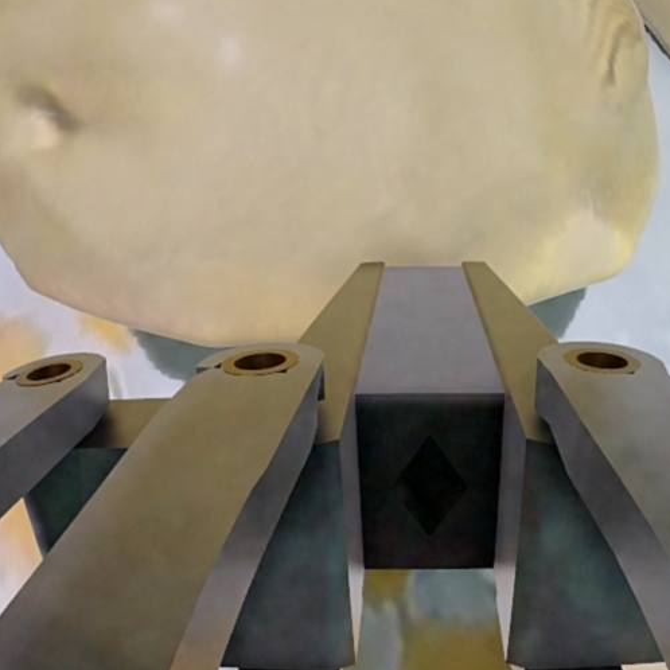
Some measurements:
Looking at the spot at (327, 341) and the spot at (8, 80), the camera sits closer to the spot at (327, 341).
The estimated depth of the spot at (389, 592) from the camera is 6.9 inches.
Seen from the camera, the spot at (476, 18) lies at a depth of 4.6 inches.
